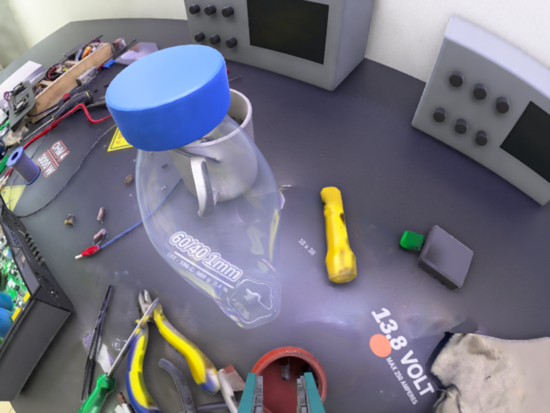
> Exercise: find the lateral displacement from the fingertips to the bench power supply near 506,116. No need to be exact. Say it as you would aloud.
Eleven inches to the right
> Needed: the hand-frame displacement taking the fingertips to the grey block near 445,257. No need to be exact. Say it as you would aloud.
Seven inches to the right / two inches up / four inches forward
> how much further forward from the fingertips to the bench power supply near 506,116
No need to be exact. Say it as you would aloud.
Five inches
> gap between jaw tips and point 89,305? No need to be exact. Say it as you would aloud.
Nine inches
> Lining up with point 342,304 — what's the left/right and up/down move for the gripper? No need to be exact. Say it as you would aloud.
Two inches to the right / zero inches up
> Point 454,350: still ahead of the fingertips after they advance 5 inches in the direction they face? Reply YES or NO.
NO
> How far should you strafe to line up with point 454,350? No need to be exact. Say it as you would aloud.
Six inches to the right
